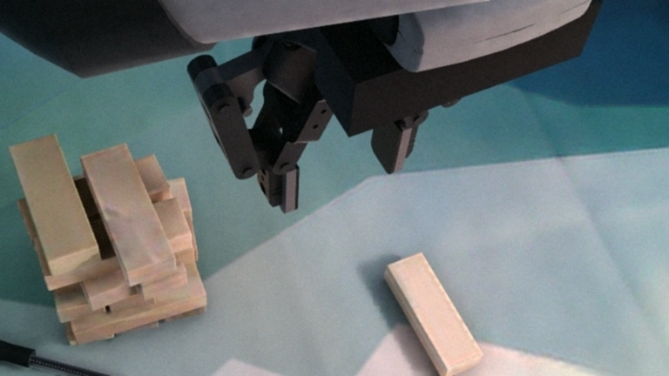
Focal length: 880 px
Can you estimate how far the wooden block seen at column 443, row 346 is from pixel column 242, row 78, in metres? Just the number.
0.24

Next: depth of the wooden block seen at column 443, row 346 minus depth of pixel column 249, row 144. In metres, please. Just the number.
0.14

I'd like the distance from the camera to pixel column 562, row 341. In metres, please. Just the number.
0.54

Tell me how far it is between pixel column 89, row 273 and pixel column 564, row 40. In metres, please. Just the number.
0.27

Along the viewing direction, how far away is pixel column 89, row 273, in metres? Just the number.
0.45

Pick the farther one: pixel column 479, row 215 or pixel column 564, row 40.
pixel column 479, row 215

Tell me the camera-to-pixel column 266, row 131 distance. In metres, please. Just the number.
0.40

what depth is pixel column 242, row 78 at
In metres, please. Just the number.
0.35

